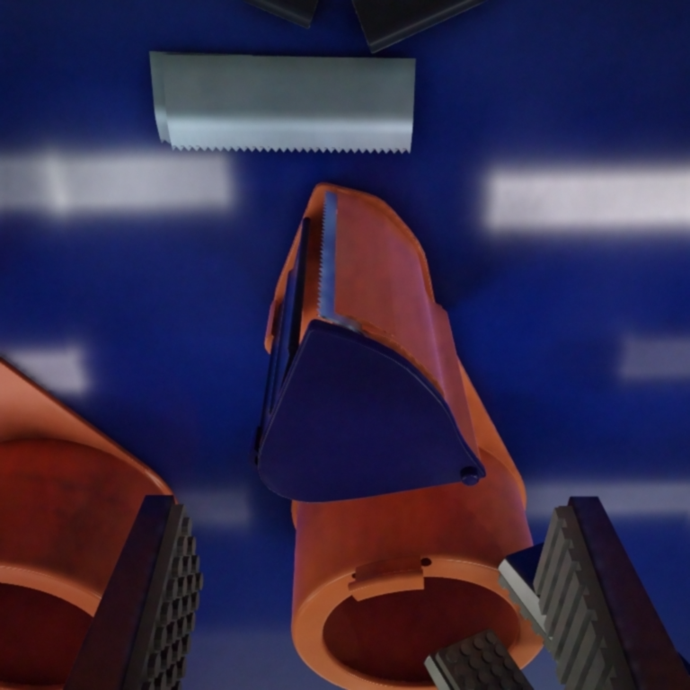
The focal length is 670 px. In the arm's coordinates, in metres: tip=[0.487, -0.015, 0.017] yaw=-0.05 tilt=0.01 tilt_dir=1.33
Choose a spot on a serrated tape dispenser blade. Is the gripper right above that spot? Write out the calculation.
Serrated tape dispenser blade: pixel (304, 114)
Spot straight below the gripper: (367, 468)
Error right in the picture ≈ -0.013 m
Error up in the picture ≈ 0.053 m
Picture right, in the arm's axes = (cos(yaw), sin(yaw)) = (cos(-0.05), sin(-0.05)) = (0.999, -0.050)
Picture up, in the arm's axes = (-sin(yaw), cos(yaw)) = (0.050, 0.999)
Move = error right * picture right + error up * picture up = -0.013 * (0.999, -0.050) + 0.053 * (0.050, 0.999) = (-0.010, 0.054) m
Target = tip + move = (0.487, -0.015) + (-0.010, 0.054) = (0.477, 0.039) m
Length of the move = sqrt((-0.010)^2 + 0.054^2) = 0.055 m
Lined up (within 0.02 m)? 0.055 >= 0.02, so no
